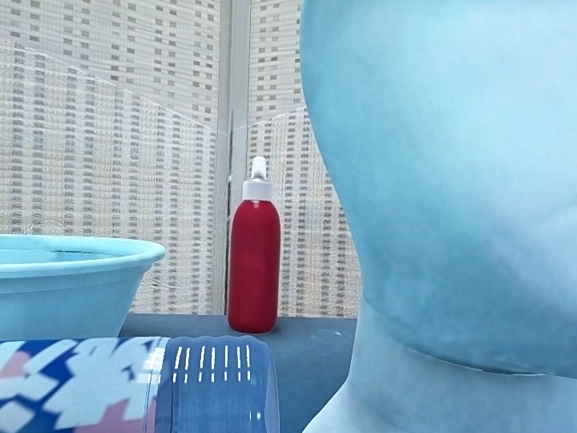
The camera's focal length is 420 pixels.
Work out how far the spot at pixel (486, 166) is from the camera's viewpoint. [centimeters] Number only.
8.9
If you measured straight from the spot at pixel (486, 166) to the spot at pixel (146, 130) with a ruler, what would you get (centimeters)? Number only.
65.8
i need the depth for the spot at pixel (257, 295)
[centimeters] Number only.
42.2
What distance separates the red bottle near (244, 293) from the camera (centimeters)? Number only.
42.2
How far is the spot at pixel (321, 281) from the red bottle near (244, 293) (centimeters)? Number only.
28.8
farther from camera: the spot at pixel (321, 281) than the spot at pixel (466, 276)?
yes
